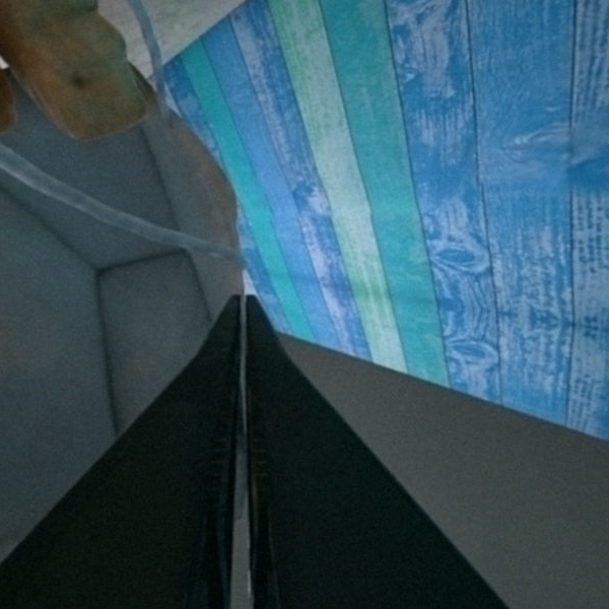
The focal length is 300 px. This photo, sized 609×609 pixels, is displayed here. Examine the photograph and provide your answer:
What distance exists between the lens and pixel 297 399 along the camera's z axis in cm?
5.1

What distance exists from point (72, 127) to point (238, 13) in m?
0.59

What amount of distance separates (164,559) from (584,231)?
0.62 metres

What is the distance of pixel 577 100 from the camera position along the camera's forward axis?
38.5cm

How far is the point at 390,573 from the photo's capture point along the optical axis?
0.112 ft

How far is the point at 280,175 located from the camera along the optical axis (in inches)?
25.91

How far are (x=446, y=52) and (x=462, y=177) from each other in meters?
0.19

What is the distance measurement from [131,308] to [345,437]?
346mm

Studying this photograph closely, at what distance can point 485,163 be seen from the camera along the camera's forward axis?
476mm

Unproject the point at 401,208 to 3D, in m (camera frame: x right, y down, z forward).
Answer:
(0.166, -0.203, 0.589)

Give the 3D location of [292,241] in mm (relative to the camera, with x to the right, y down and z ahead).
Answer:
(-53, -194, 796)

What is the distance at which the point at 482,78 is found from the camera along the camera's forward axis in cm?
39.5

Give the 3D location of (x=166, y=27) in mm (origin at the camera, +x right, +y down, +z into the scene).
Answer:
(-233, -468, 359)

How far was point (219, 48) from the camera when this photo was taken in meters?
0.49

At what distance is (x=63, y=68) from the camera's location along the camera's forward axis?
0.07 m

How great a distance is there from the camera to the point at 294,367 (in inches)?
2.31
